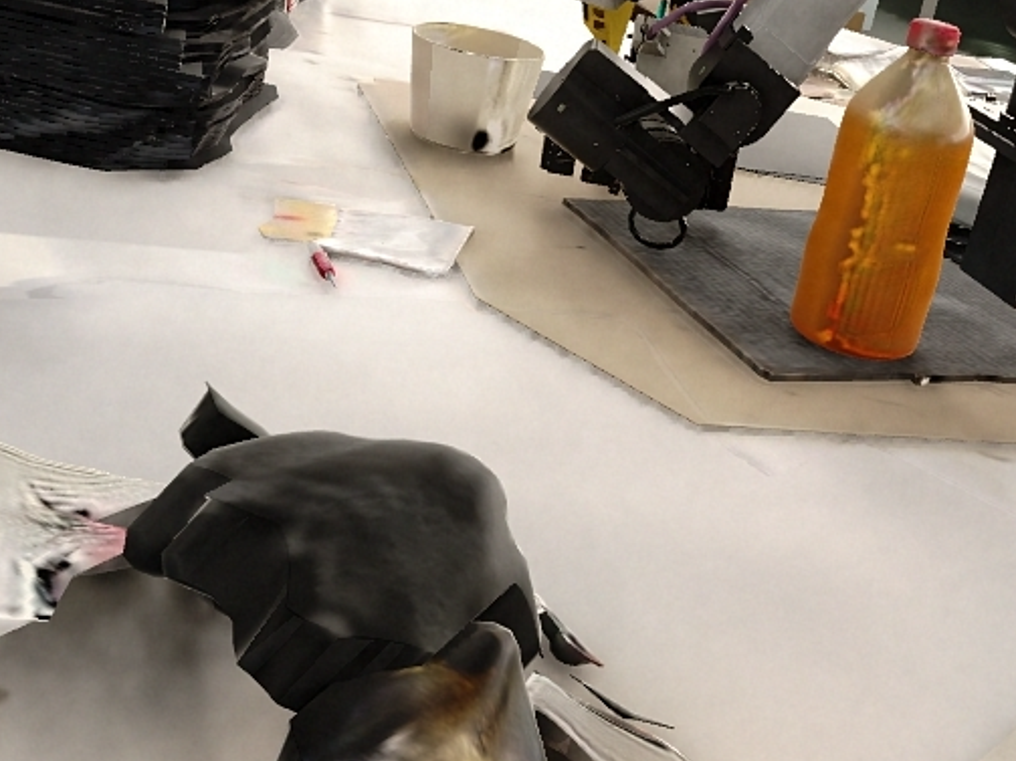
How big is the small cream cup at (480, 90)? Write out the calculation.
Physical size ≈ 10.1 cm
Edges: (410, 79), (531, 99)
Size in the image = √((531 − 410)² + (99 − 79)²) = 123 px
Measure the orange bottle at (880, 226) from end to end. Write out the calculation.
Physical size ≈ 20.0 cm
Edges: (847, 354), (926, 52)
Size in the image = √((926 − 847)² + (354 − 52)²) = 312 px
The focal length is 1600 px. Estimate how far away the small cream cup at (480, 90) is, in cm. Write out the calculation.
Depth = focal length × physical size / size in the image = 1600 × 10.1 / 123 = 131.4 cm
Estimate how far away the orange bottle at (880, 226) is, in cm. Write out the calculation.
Depth = focal length × physical size / size in the image = 1600 × 20.0 / 312 = 102.6 cm
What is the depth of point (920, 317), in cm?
105.7
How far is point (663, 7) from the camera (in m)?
1.30
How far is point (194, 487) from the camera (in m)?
0.58
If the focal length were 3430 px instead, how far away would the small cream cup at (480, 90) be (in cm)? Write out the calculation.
Depth = focal length × physical size / size in the image = 3430 × 10.1 / 123 = 281.7 cm
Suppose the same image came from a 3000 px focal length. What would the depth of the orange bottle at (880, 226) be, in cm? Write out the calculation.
Depth = focal length × physical size / size in the image = 3000 × 20.0 / 312 = 192.3 cm
